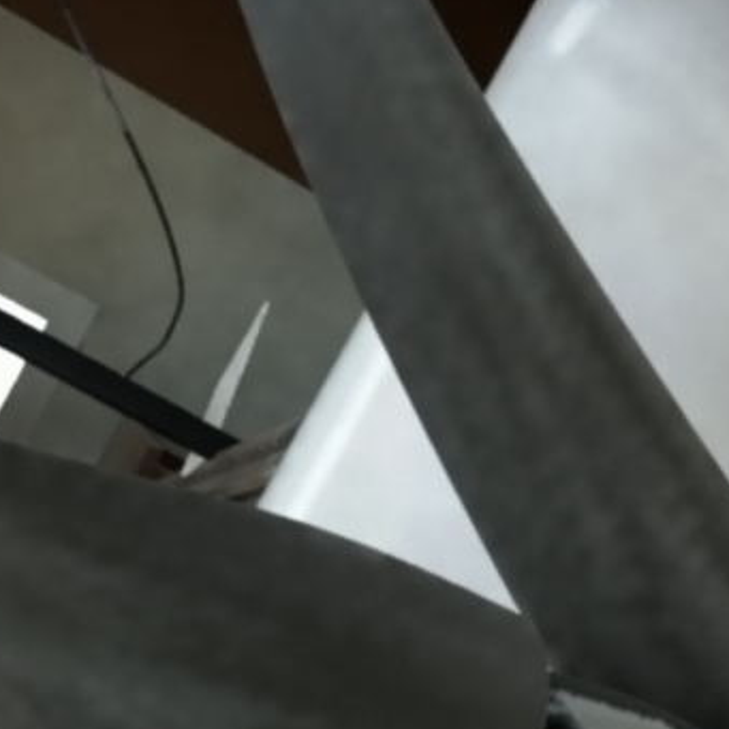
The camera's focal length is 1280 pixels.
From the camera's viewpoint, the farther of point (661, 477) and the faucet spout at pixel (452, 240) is the faucet spout at pixel (452, 240).
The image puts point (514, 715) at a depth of 77 mm.
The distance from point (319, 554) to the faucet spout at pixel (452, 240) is 65 mm.
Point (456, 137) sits 147 mm from the camera.
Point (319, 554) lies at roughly 84 mm from the camera.
